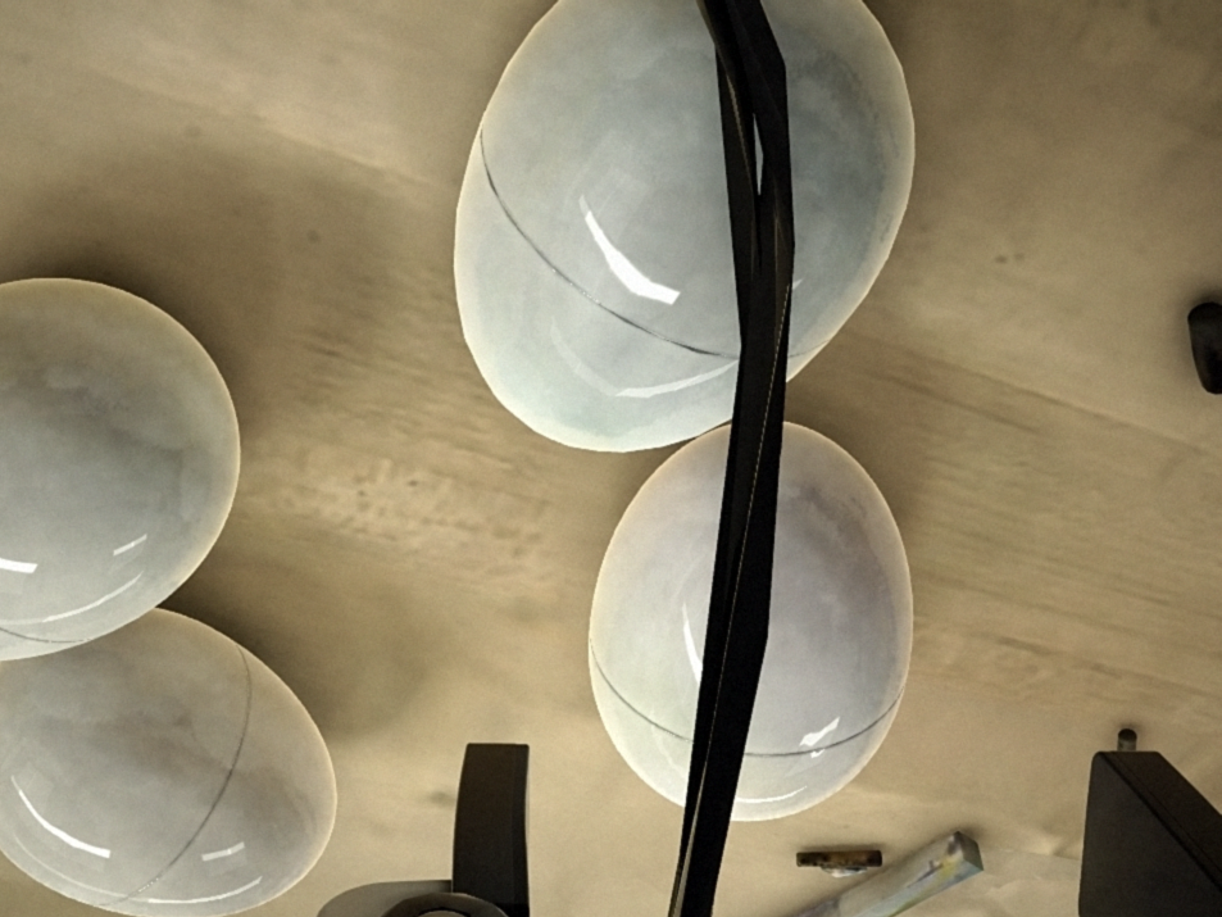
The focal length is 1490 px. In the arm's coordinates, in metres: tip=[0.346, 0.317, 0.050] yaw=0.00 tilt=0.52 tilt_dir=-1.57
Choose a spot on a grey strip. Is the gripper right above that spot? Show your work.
Grey strip: at (890, 885)
Going straight down, the gripper lands at: (779, 659)
Gap right in the image: about 0.040 m
Gap up in the image: about -0.111 m
Image right, in the arm's axes = (cos(yaw), sin(yaw)) = (cos(0.00), sin(0.00)) = (1.000, 0.000)
Image up, in the arm's axes = (-sin(yaw), cos(yaw)) = (0.000, 1.000)
Move = gap right * image right + gap up * image up = 0.040 * (1.000, 0.000) + (-0.111) * (0.000, 1.000) = (0.040, -0.111) m
Goal = tip + move = (0.346, 0.317) + (0.040, -0.111) = (0.386, 0.206) m
Distance to move = sqrt(0.040^2 + (-0.111)^2) = 0.118 m
Lined up (within 0.02 m)? 0.118 >= 0.02, so no
